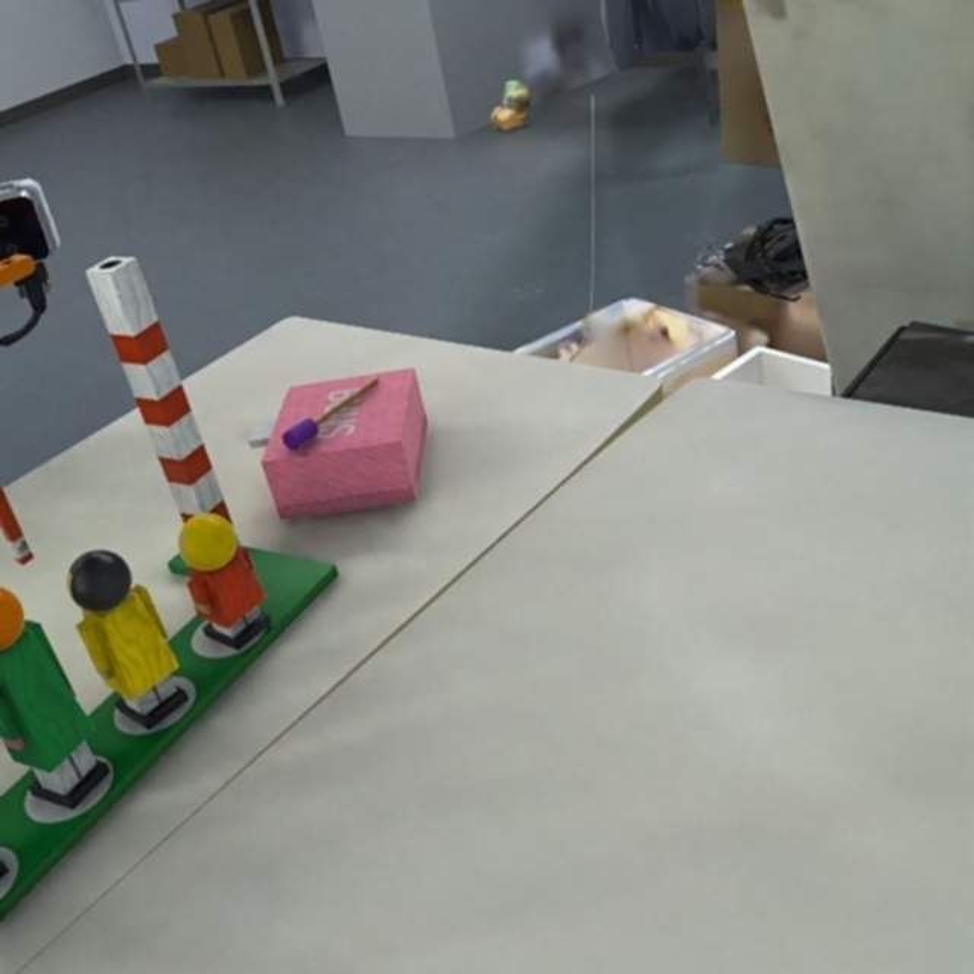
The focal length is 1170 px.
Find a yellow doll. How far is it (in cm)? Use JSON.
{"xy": [128, 614], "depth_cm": 58.0}
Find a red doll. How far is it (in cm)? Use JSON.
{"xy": [233, 603], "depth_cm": 63.6}
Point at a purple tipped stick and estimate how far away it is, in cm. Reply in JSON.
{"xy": [297, 436], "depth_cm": 74.3}
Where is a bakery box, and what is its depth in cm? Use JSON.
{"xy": [382, 428], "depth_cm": 75.5}
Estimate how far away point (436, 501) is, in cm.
75.7
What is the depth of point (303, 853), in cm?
52.5
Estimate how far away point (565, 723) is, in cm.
56.3
